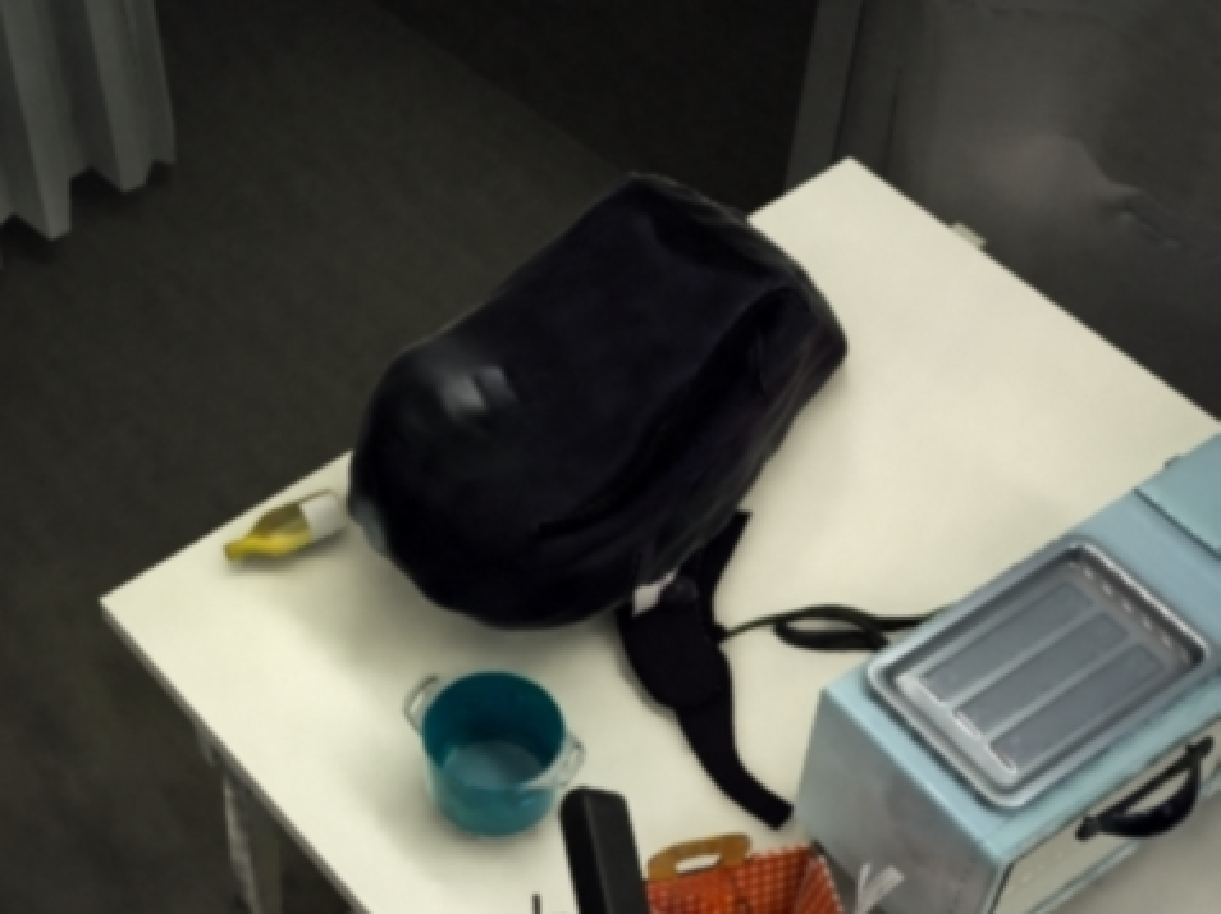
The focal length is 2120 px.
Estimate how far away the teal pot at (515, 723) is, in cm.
168.0
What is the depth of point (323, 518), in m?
1.870
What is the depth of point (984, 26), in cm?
233.5
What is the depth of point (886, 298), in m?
2.051
